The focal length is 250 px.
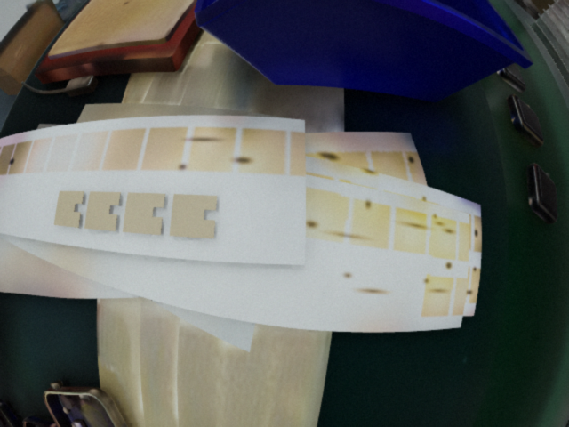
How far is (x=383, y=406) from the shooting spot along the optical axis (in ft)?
0.27

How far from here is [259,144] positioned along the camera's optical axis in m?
0.09

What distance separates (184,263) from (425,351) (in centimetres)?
10.9

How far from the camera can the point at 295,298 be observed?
0.272 ft

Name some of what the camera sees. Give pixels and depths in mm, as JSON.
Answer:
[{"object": "tan sticker", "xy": [147, 223], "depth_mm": 77}, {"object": "white card sheet strip", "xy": [268, 197], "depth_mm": 86}]

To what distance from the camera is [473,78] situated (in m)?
0.08

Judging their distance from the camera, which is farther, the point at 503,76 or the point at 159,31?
the point at 503,76

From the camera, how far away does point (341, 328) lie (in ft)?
0.27

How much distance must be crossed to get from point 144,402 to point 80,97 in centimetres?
15.1

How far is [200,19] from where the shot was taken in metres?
0.05

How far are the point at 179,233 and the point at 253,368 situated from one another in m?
0.06

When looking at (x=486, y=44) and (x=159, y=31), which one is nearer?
(x=486, y=44)

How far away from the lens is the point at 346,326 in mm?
83

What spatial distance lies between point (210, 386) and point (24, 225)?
0.11 meters

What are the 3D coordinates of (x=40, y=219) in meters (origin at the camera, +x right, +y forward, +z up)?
(-0.108, 0.072, -0.003)

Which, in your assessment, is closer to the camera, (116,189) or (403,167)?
(116,189)

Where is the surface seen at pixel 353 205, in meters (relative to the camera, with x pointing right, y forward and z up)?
(0.026, 0.092, 0.003)

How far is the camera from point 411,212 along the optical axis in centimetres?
9.5
